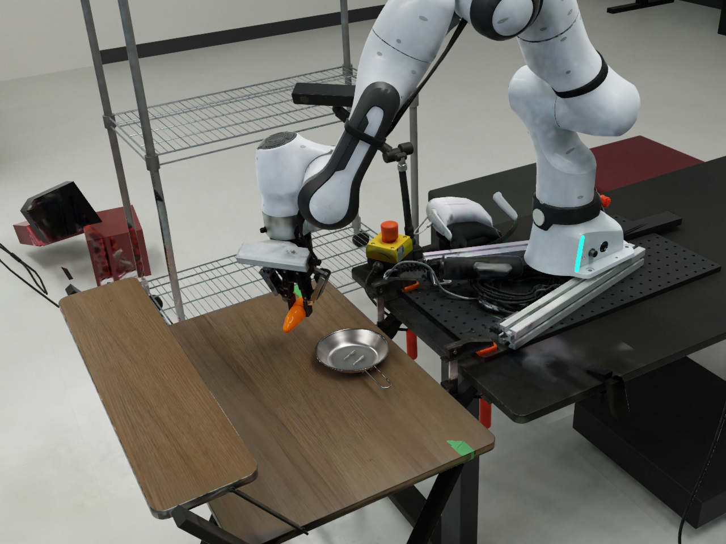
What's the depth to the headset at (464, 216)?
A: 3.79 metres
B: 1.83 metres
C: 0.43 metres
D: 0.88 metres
B
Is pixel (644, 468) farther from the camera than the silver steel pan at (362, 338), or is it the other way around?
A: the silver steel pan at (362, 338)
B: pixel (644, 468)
B
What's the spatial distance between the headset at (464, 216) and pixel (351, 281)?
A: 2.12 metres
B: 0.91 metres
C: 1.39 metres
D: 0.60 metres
C
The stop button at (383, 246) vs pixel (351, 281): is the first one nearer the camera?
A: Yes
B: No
A
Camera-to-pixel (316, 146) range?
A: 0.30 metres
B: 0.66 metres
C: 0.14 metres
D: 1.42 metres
D
